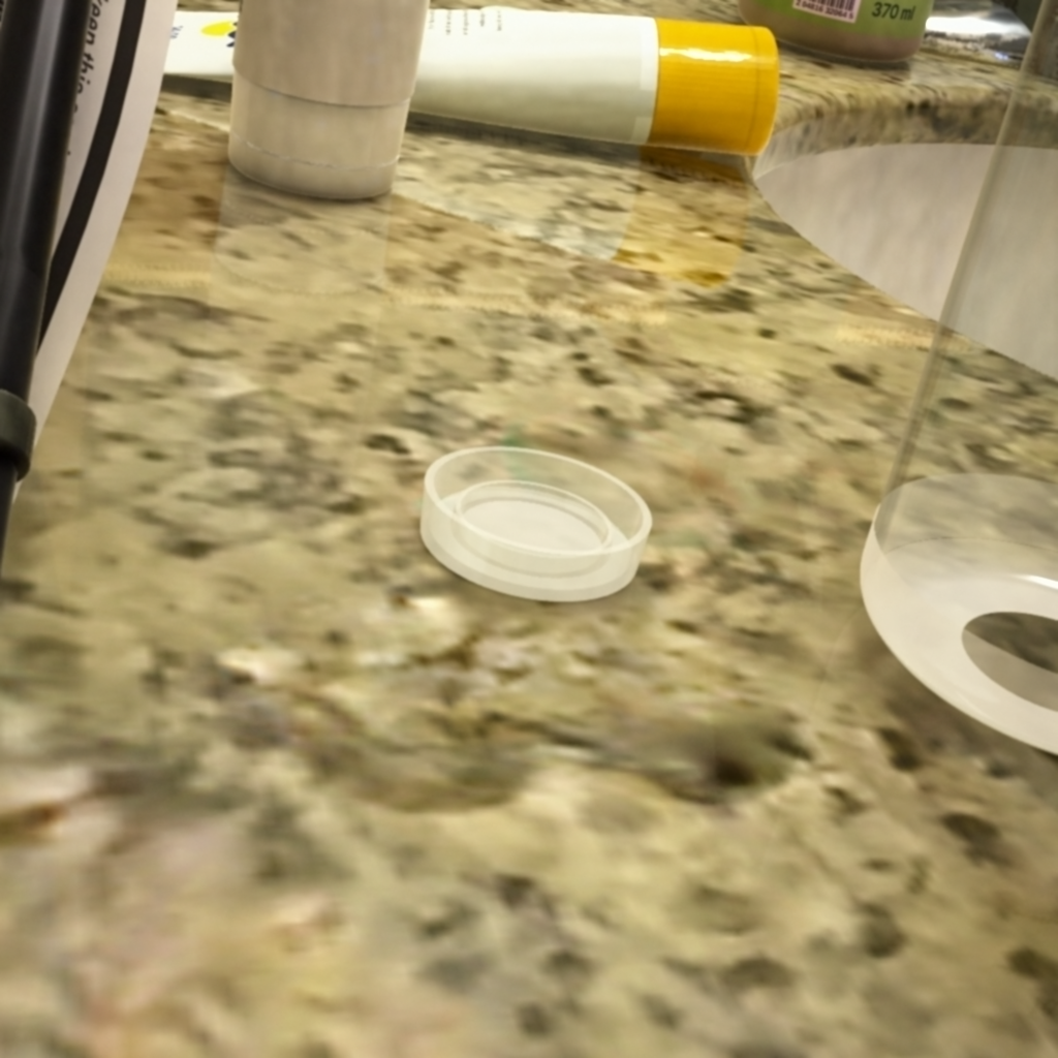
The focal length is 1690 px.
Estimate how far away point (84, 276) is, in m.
0.20
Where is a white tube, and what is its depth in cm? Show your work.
Location: (612, 66)
Edges: (589, 138), (601, 14)
Apparent size = √((601 − 589)² + (138 − 14)²) = 125 px
True size ≈ 3.1 cm
Depth = focal length × true size ÷ apparent size = 1690 × 3.1 ÷ 125 = 41.9 cm
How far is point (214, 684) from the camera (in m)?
0.19
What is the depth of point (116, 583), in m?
0.21
